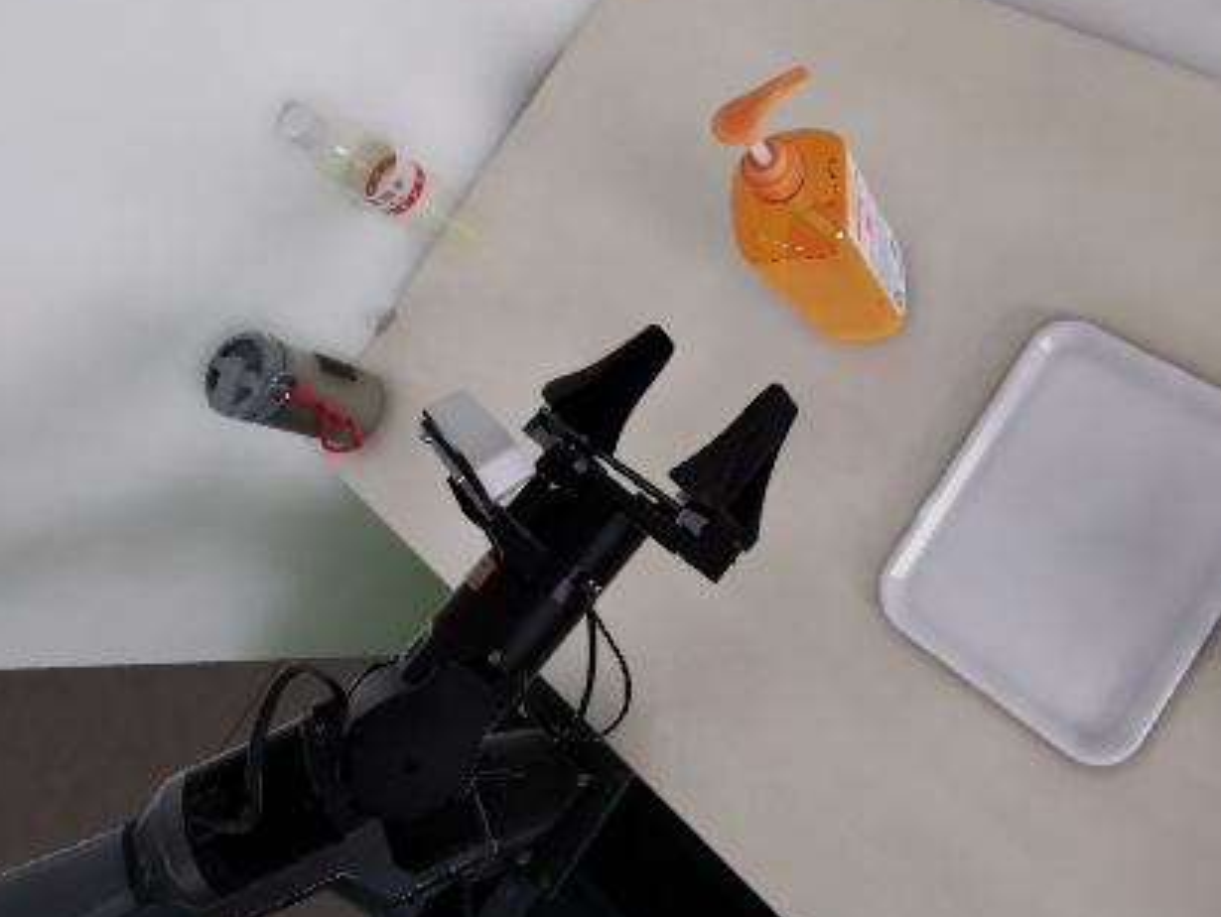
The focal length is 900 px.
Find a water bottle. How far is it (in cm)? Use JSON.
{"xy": [370, 180], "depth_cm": 77.2}
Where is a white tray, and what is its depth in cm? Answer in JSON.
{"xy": [1085, 451], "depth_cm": 64.4}
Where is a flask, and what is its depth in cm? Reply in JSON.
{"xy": [272, 400], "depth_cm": 77.1}
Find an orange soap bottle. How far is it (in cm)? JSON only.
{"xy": [799, 257], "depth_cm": 55.8}
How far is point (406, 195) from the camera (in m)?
0.807
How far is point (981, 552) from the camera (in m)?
0.649
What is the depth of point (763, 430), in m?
0.431
